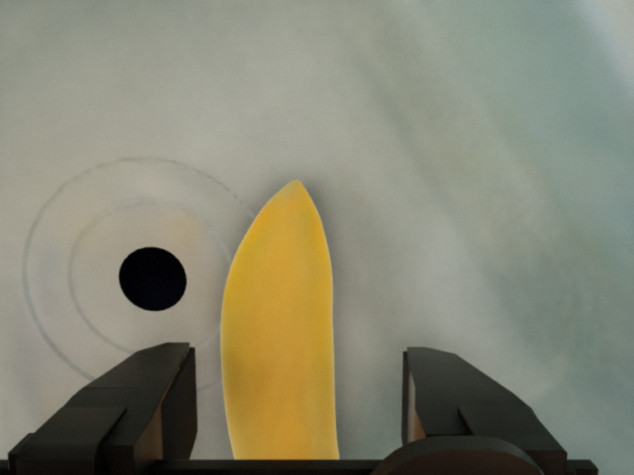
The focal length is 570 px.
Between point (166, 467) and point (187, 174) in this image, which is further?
point (187, 174)

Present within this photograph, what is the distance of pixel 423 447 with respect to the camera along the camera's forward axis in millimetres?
77

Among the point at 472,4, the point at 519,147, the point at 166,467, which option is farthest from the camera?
the point at 519,147

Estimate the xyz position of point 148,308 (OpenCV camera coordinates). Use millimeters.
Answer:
(-52, 22, 176)

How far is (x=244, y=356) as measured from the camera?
4.98 inches

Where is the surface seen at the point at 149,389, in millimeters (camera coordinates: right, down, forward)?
(-30, 28, 104)

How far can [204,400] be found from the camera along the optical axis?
15.8 cm

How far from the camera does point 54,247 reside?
15.1 centimetres

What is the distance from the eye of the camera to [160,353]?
0.12 meters

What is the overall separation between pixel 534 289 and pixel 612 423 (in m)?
0.04

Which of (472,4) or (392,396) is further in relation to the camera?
(392,396)

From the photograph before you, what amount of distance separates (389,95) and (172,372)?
85 millimetres

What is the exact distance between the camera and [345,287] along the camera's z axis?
6.05 inches

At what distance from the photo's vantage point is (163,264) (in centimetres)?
17.4

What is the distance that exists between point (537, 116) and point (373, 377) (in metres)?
0.08

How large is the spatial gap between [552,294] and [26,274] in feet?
0.46

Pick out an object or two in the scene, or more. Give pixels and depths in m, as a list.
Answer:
- banana [264, 299]: 0.126 m

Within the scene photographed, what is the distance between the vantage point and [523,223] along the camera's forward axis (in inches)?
5.93
